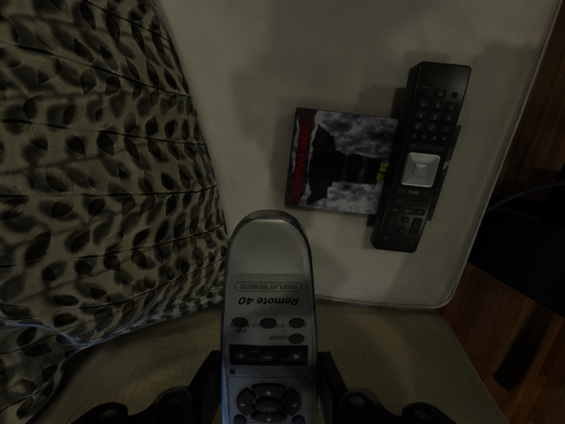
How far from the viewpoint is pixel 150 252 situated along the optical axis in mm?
212

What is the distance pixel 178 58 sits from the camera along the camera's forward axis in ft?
0.81

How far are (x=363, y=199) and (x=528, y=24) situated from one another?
0.26m

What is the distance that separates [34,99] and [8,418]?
256 millimetres

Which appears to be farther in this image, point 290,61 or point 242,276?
point 290,61

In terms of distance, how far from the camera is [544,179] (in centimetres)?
84.6

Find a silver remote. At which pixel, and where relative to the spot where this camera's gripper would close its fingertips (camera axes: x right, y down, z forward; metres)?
(252,371), offset (-0.007, -0.011, -0.021)

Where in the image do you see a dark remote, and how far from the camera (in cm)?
(423, 148), 22.9 cm

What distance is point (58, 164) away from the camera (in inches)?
6.35

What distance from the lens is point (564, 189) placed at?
0.69 metres

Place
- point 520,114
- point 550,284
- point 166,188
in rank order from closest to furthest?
point 166,188 → point 550,284 → point 520,114

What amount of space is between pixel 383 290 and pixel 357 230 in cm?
10.9

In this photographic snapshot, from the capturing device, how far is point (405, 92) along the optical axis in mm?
232

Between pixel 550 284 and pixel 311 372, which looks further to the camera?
pixel 550 284

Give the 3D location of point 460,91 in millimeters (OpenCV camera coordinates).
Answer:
(162, -110, 215)

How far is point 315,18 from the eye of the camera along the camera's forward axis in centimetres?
24.7

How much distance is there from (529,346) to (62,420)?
160.4 cm

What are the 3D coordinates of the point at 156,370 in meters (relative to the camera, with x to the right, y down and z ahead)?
(-0.139, 0.175, 0.262)

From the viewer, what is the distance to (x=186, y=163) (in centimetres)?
23.5
